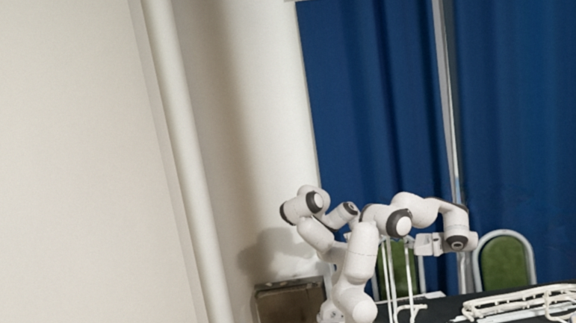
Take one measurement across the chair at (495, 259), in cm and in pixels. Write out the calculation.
Physical span ≈ 33.9 cm
Opposite edges: (472, 263), (534, 254)
Span in the image = sqrt((534 - 472)^2 + (263 - 254)^2) = 63 px
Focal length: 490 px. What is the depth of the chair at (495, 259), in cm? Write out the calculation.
Distance = focal length * physical span / span in the image = 490 * 33.9 / 63 = 263.7 cm
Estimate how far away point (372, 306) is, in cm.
170.6
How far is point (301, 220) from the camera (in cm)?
223.1
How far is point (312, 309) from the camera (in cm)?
311.3
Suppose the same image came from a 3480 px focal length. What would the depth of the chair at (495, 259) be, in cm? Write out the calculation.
Distance = focal length * physical span / span in the image = 3480 * 33.9 / 63 = 1872.6 cm
